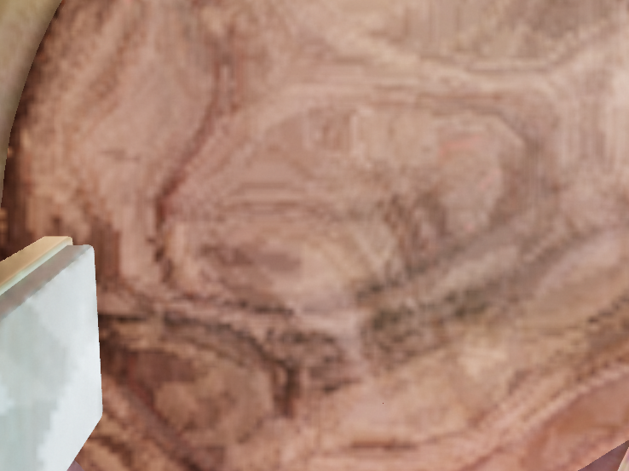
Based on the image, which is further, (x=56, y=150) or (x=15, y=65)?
(x=15, y=65)

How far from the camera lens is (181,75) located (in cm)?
14.8

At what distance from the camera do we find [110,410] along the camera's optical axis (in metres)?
0.158

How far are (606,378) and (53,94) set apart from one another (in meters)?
0.101

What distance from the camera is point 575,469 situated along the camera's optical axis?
0.559 ft

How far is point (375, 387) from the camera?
0.492 feet

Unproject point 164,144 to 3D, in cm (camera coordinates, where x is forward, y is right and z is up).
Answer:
(14.9, -2.3, 1.4)

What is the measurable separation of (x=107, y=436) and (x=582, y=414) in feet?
0.263

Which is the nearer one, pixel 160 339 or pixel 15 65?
pixel 160 339

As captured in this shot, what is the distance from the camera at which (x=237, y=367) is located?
149 mm

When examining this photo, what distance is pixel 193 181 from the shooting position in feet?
0.486

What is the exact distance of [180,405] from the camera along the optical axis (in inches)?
6.05

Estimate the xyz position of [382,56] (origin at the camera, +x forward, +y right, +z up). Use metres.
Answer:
(0.145, 0.010, 0.027)

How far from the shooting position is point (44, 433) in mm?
100

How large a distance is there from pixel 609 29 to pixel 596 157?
0.019m

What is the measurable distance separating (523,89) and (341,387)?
0.177 feet

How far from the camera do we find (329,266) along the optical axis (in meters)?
0.147

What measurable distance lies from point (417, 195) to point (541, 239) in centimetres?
2.0

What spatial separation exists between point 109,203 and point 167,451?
0.138 feet

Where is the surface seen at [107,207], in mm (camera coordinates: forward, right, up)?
(151, -33, 4)
